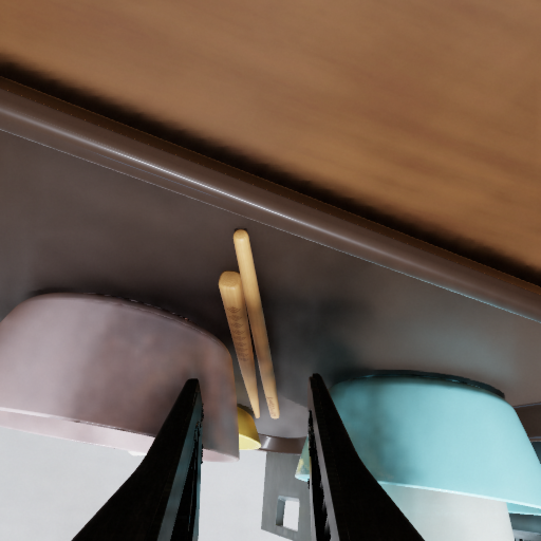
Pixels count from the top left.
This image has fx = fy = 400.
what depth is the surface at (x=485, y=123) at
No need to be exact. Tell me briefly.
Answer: That's 3 inches.
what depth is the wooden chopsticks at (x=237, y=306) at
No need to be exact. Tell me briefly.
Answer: That's 5 inches.
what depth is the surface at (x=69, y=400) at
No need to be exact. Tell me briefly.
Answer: That's 5 inches.
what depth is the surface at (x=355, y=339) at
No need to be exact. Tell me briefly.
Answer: That's 6 inches.
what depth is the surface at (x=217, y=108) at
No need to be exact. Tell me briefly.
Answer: That's 3 inches.
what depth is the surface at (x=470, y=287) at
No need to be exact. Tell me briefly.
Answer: That's 3 inches.
